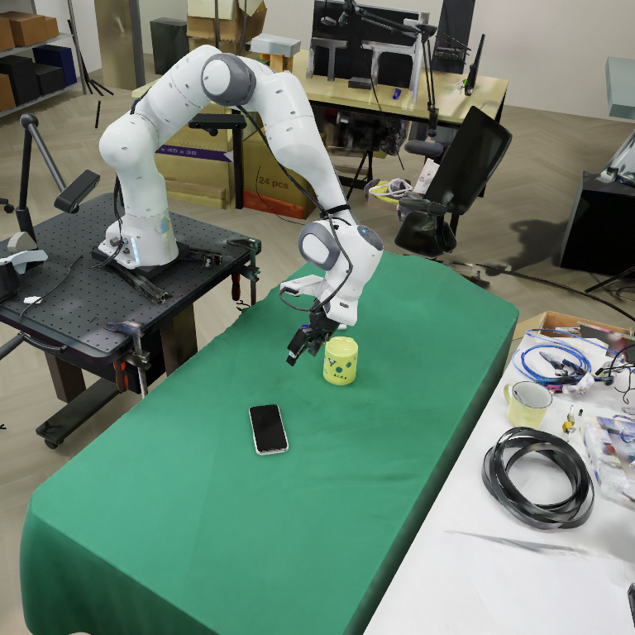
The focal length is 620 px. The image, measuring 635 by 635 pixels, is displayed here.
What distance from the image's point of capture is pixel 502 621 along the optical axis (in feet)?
3.712

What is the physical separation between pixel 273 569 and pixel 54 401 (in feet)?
5.555

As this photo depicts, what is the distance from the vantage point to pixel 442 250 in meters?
2.841

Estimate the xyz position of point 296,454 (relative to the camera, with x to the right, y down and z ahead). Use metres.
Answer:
(-0.048, 0.309, 1.394)

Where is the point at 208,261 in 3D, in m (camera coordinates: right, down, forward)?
(-0.309, -0.159, 1.754)

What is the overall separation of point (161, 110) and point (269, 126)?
0.953ft

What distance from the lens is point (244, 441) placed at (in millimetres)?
1426

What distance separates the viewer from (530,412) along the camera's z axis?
1483 mm

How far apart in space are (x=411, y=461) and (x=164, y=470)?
54.7cm

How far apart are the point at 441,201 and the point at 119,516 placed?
2.122m

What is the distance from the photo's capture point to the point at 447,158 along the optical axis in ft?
9.054

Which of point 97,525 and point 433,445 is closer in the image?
point 97,525

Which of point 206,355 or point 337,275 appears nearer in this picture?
point 337,275

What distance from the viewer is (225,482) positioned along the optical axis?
52.27 inches

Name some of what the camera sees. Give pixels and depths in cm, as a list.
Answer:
- black coiled band (506, 500): 131.0 cm
- black smartphone (271, 420): 147.0 cm
- yellow green mug (341, 346): 157.5 cm

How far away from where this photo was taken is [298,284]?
1347mm

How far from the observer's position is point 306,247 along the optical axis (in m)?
1.309

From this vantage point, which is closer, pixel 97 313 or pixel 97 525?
pixel 97 525
